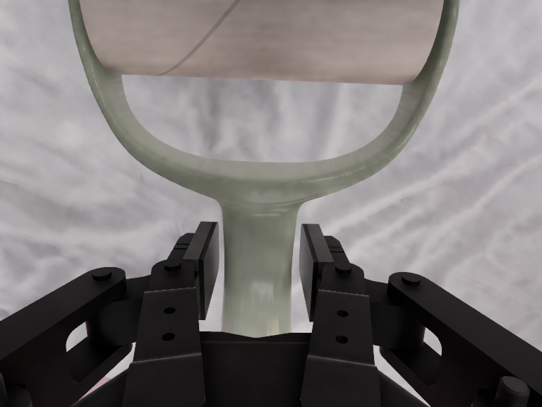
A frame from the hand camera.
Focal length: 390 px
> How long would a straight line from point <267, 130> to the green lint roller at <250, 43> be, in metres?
0.121
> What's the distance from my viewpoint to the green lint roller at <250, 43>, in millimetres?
112
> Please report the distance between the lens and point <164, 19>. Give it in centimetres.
10.7
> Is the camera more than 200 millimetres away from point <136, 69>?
No
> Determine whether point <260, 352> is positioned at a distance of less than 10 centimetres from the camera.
Yes
